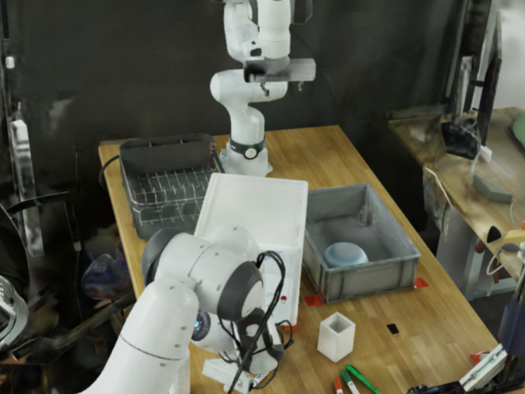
- Would the white square pen holder at [342, 330] go between two walls 0.14 m apart? Write 1 for yes and 0 for no.
= 1
- Length of the straight line joining the white square pen holder at [342, 330] and the dish rack at [170, 211], in meters? Leave out the unit.
= 0.67
